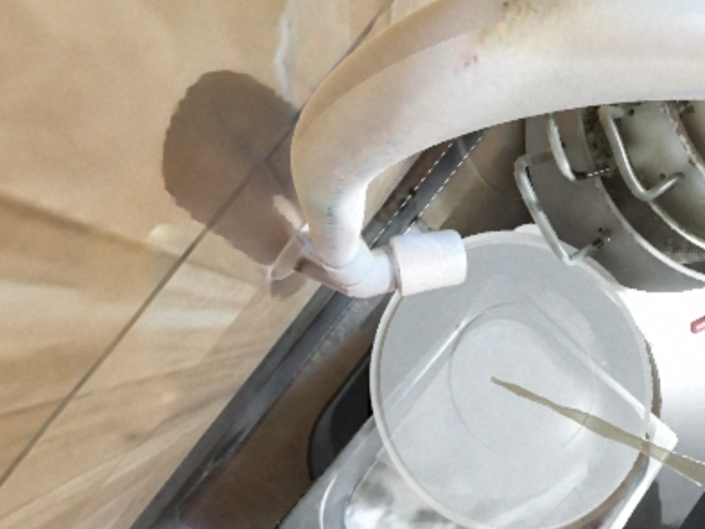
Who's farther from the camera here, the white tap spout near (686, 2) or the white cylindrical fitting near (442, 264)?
the white cylindrical fitting

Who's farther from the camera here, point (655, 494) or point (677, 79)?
point (655, 494)

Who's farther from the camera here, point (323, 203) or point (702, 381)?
point (702, 381)

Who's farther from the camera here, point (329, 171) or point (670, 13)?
point (329, 171)

